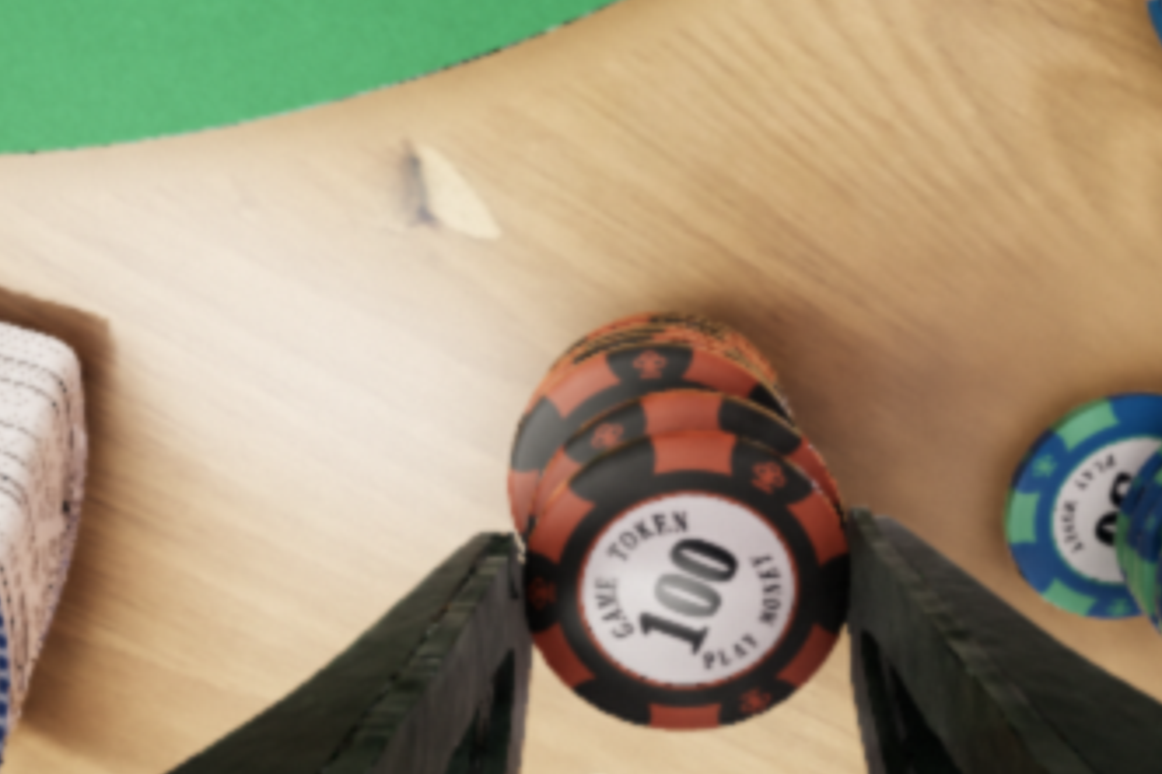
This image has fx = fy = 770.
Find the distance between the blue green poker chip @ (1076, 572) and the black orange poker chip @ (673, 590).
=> 7.4 cm
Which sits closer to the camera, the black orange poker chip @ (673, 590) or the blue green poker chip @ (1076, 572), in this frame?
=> the black orange poker chip
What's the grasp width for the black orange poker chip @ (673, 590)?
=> 3.9 cm
